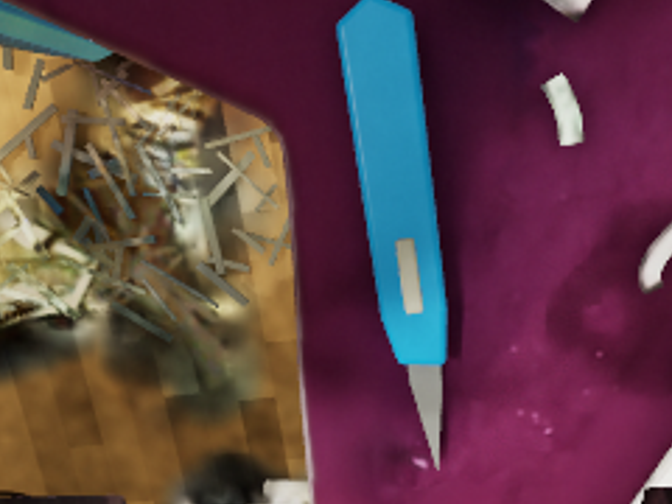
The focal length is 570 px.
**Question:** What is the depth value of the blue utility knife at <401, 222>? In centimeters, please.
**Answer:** 20.3cm.

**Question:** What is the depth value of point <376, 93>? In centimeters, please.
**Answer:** 19.8cm.

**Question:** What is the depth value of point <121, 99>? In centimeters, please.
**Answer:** 72.3cm.

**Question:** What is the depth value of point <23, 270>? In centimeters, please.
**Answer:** 76.0cm.

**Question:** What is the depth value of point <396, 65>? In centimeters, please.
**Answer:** 19.5cm.

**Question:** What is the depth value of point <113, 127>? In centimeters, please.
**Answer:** 71.2cm.

